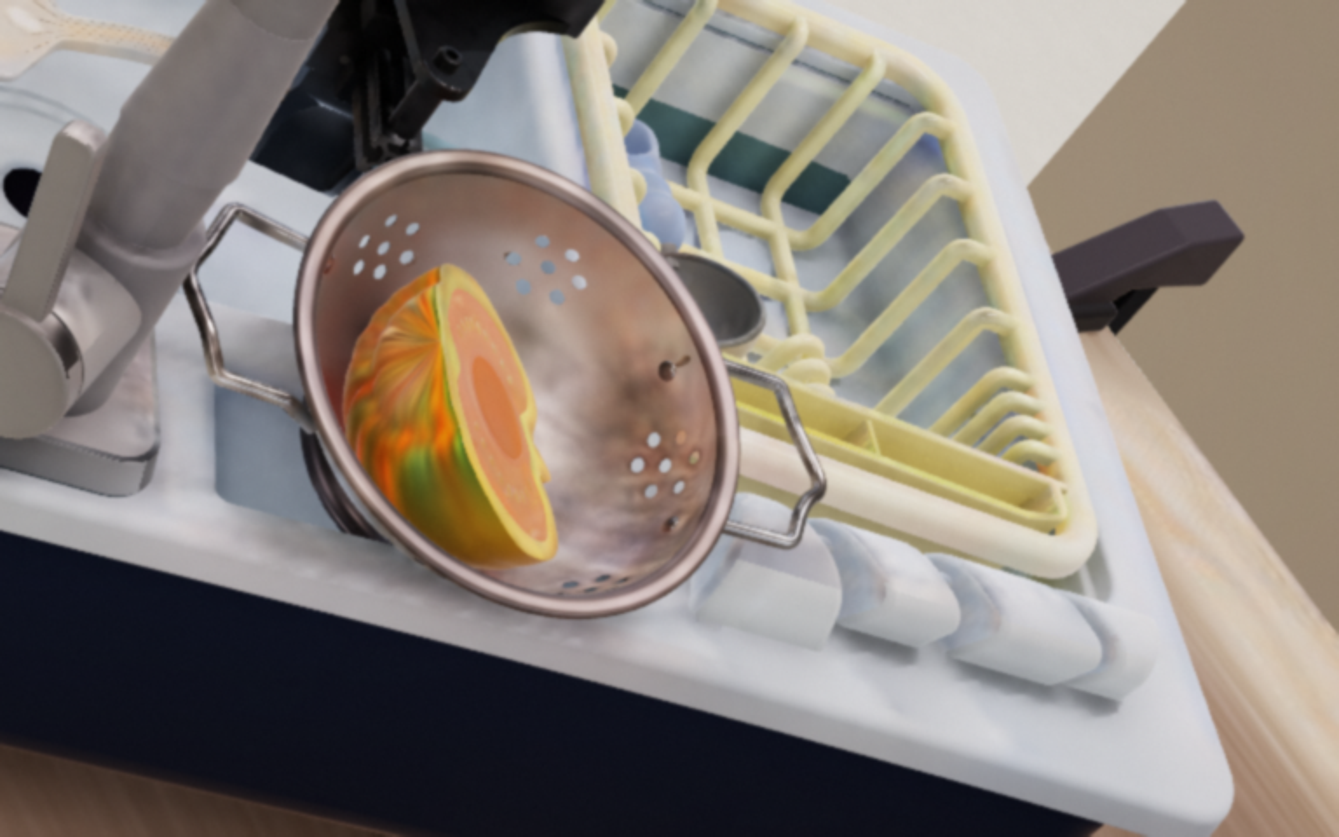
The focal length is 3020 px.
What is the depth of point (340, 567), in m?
0.573
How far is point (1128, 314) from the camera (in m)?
1.004
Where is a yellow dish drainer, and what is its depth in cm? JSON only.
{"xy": [877, 449], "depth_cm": 68.8}
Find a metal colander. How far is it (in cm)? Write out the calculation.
Location: (577, 351)
Edge pixels: (326, 210), (683, 582)
Span in pixels = √((683 - 326)² + (582 - 210)²) = 516 px
True span ≈ 9.9 cm
Depth = focal length × true span / span in pixels = 3020 × 9.9 / 516 = 57.9 cm
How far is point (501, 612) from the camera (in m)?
0.590
